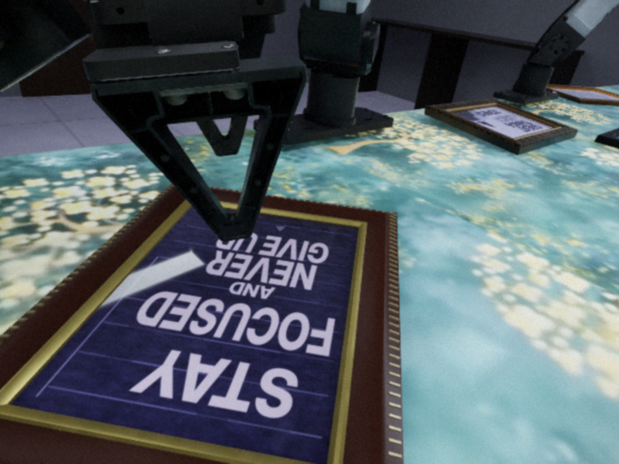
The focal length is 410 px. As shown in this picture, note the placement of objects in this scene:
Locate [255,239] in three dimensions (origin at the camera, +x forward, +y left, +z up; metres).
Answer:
(0.276, 0.036, -0.005)

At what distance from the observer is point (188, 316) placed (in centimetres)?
20.9

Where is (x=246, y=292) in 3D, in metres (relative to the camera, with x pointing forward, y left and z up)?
(0.229, 0.035, -0.034)

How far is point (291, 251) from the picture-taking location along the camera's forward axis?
26.7 cm

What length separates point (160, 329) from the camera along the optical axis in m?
0.200

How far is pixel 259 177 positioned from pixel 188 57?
0.191 ft

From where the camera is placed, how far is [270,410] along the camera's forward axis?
0.168 m

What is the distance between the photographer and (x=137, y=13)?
5.23 inches

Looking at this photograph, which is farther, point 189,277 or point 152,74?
point 189,277

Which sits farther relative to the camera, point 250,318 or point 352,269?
point 352,269

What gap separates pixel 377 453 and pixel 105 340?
131 millimetres

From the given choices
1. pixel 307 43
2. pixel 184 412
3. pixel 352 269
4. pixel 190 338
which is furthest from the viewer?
pixel 307 43

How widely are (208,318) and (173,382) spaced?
1.57 inches

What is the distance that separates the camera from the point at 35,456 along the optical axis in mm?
139

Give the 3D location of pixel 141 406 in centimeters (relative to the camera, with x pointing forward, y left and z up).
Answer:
(16.5, 6.7, -7.0)

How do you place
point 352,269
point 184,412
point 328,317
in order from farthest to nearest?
point 352,269 > point 328,317 > point 184,412

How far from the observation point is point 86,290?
0.213m

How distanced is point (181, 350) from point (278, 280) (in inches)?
2.74

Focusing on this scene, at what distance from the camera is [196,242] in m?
0.267

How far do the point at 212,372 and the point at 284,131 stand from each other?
109mm

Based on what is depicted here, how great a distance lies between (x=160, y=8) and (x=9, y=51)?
3.11 inches

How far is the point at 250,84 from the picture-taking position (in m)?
0.131

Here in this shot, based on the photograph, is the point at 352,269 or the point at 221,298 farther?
the point at 352,269
